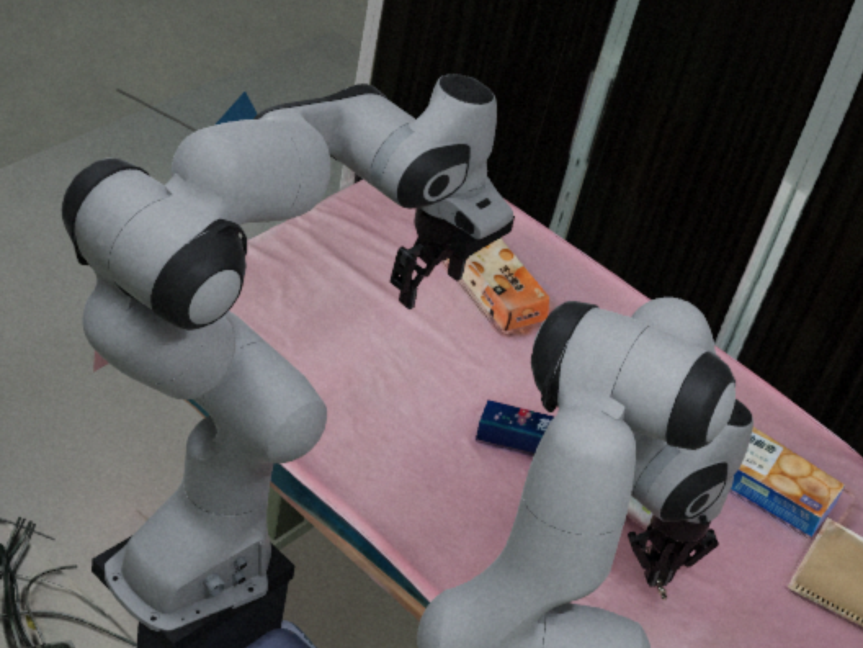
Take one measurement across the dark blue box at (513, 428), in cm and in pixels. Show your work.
Real span ≈ 6.2 cm
Edge pixels: (509, 446), (519, 407)
Apparent span = √((519 − 509)² + (446 − 407)²) = 40 px
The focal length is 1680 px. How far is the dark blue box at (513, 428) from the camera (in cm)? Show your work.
Distance = focal length × real span ÷ apparent span = 1680 × 6.2 ÷ 40 = 260.4 cm
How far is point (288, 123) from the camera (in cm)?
180.9
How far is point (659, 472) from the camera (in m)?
2.068
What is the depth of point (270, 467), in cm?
210.1
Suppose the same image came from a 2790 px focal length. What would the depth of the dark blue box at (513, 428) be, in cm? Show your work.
Distance = focal length × real span ÷ apparent span = 2790 × 6.2 ÷ 40 = 432.4 cm
